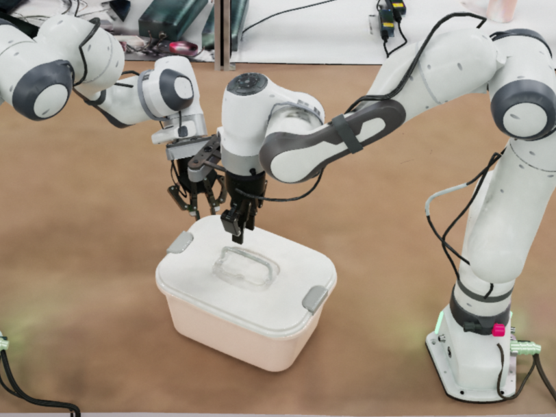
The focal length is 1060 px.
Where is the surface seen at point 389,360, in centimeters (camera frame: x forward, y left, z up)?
(215.4, -22.7, -31.0)

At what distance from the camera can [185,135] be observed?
2211mm

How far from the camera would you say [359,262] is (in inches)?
92.88

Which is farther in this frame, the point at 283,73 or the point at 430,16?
the point at 430,16

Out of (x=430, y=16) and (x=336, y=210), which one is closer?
(x=336, y=210)

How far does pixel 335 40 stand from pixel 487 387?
127.6cm

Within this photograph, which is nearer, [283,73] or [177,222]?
[177,222]

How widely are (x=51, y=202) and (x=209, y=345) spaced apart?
58.0cm

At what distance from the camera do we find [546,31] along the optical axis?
309.1cm

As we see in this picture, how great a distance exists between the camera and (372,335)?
220.2cm

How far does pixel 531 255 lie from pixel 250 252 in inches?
26.66

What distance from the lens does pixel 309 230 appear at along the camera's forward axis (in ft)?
7.975

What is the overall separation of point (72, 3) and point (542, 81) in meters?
1.815

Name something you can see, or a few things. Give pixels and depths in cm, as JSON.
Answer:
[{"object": "pink box", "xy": [263, 357], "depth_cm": 208.8}, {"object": "power brick", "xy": [389, 22], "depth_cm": 303.8}]

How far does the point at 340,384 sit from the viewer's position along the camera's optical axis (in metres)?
2.105

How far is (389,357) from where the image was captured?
7.090 feet

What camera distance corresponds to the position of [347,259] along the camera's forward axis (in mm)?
2366

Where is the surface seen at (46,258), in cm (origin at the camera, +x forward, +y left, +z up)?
(233.7, 50.7, -11.0)
